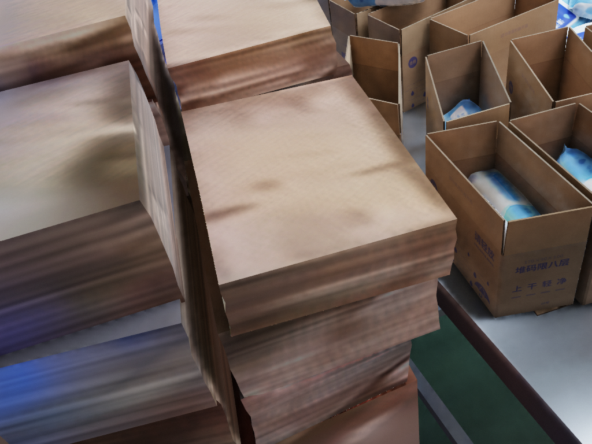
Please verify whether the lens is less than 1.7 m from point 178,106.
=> Yes.
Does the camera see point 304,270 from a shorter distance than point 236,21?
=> Yes.
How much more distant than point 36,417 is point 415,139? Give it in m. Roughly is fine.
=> 0.45
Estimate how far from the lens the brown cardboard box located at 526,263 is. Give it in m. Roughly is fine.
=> 0.63
